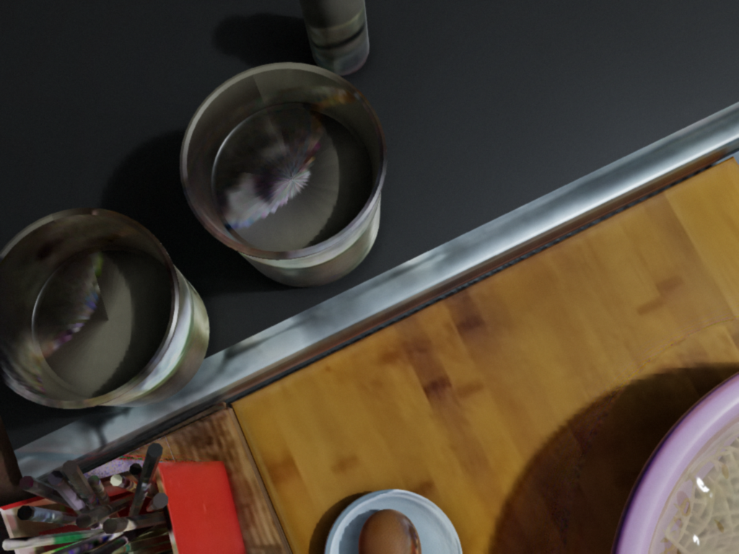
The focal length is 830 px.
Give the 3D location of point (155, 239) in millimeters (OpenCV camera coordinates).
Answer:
(-132, -23, 509)

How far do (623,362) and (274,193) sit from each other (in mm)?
289

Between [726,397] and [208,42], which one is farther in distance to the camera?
[208,42]

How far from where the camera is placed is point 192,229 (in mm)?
634

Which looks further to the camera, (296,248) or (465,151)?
(465,151)

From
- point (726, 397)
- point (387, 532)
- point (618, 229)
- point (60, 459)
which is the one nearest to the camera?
point (726, 397)

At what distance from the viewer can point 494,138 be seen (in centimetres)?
63.8

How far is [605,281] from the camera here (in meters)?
0.633

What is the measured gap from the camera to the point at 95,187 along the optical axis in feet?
2.118

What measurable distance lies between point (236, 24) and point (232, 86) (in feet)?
0.564

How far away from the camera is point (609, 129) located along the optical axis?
0.635 meters

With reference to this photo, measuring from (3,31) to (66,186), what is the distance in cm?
15.0

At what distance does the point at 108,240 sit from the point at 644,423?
1.327 ft

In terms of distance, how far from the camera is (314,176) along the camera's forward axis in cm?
54.8

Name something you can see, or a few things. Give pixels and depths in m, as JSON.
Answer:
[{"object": "dark-tipped stick", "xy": [22, 514], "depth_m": 0.361}, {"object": "metal container", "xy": [122, 312], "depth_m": 0.554}, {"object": "chopstick", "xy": [35, 540], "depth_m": 0.413}]

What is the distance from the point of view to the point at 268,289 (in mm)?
620

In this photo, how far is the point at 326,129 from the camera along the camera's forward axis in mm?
555

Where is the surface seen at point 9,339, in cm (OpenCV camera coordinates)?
(-22.9, 4.0, 52.3)
